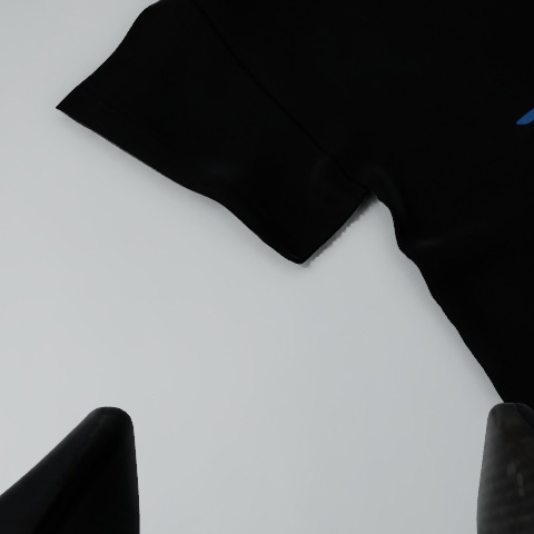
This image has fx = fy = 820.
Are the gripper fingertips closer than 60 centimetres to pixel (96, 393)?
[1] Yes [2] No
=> [1] Yes
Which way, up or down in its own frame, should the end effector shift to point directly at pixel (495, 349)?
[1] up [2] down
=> [2] down
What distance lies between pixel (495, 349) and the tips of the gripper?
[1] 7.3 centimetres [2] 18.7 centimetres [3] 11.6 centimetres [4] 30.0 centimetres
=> [4] 30.0 centimetres
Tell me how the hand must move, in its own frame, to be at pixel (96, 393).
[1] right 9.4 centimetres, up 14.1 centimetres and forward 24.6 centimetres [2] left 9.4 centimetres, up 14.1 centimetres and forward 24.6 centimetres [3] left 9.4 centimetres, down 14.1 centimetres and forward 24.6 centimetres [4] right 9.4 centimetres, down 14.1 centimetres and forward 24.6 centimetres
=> [3] left 9.4 centimetres, down 14.1 centimetres and forward 24.6 centimetres
